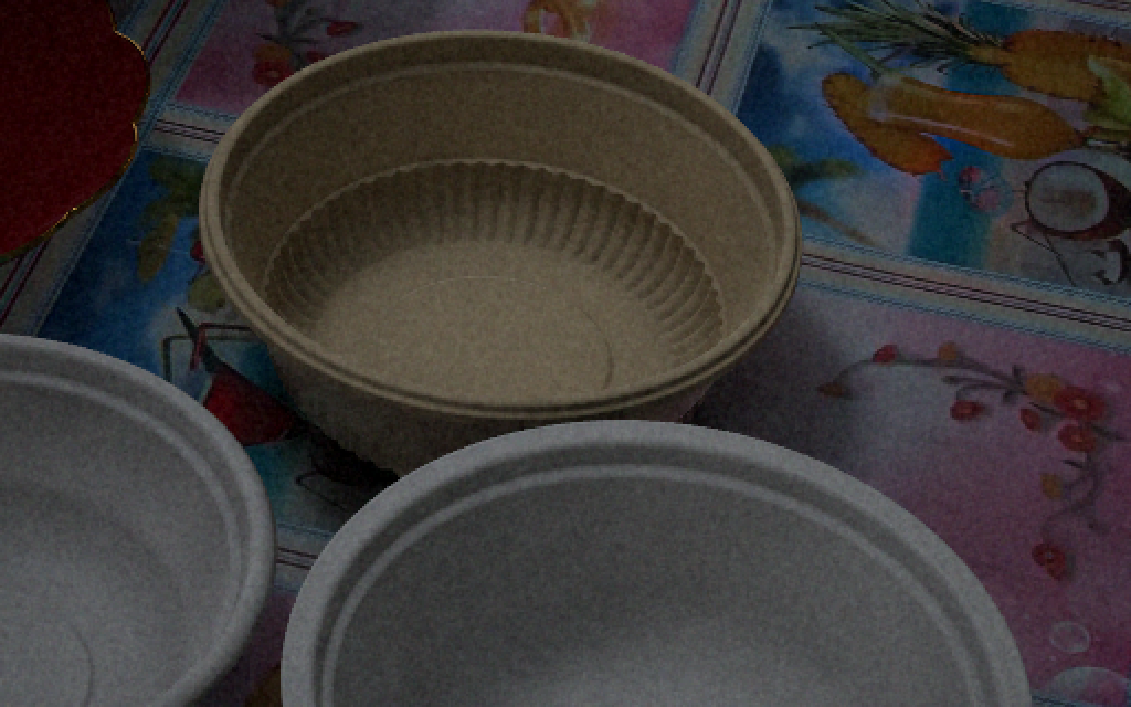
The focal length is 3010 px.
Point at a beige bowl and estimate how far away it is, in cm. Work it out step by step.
Position in the image: (582, 239)
Endpoints: (221, 290), (788, 183)
Size in the image = sqrt((788 - 221)**2 + (290 - 183)**2) = 577 px
Real size ~ 14.5 cm
Depth = focal length * real size / size in the image = 3010 * 14.5 / 577 = 75.6 cm
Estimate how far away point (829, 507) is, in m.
0.663
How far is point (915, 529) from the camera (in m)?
0.654
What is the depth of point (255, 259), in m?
0.746
